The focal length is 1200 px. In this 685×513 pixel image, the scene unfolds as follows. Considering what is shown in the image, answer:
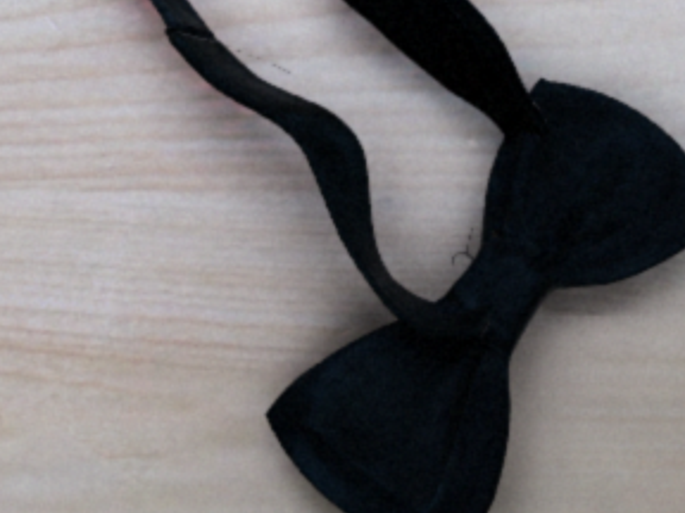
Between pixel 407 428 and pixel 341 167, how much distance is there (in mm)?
50

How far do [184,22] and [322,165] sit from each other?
4.5cm

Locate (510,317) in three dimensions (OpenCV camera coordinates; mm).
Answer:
(32, 11, 226)

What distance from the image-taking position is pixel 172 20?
0.241m

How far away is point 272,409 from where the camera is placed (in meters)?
0.235

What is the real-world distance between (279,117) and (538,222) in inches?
2.11

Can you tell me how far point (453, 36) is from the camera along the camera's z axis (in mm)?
240

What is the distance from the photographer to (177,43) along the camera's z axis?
0.782 feet

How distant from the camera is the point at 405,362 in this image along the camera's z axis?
0.225 metres

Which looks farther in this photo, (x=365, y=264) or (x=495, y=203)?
(x=495, y=203)

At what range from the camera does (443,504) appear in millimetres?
217

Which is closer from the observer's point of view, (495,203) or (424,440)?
(424,440)

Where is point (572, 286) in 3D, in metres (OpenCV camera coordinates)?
(0.045, 0.006, 0.235)

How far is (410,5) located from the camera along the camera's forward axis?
0.242m

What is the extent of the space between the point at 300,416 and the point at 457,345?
33mm

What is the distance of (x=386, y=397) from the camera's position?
8.82 inches
